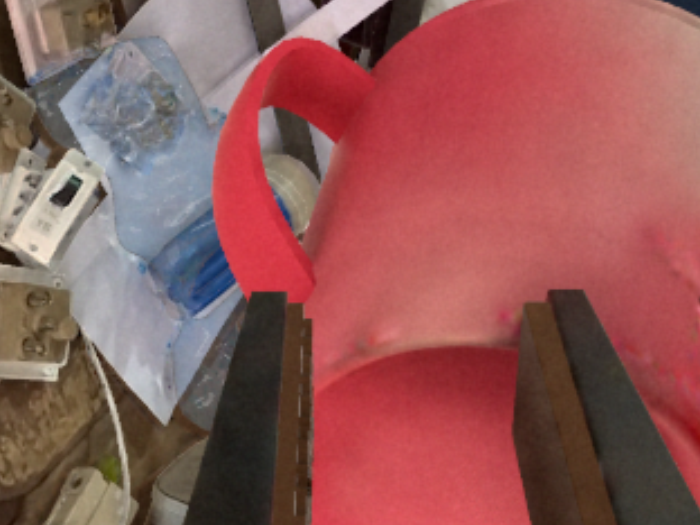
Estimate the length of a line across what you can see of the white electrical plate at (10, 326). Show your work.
Actual size ~ 6.5 cm
Opposite edges: (13, 378), (25, 269)
Apparent size = sqrt((25 - 13)**2 + (378 - 269)**2) = 110 px
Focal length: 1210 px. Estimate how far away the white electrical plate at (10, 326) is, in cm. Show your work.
Depth = focal length * actual size / apparent size = 1210 * 6.5 / 110 = 71.5 cm
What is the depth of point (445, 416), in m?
0.17
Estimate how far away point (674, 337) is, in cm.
15.9
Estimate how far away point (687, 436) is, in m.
0.16
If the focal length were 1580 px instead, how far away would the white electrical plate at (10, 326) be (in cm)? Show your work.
Depth = focal length * actual size / apparent size = 1580 * 6.5 / 110 = 93.4 cm
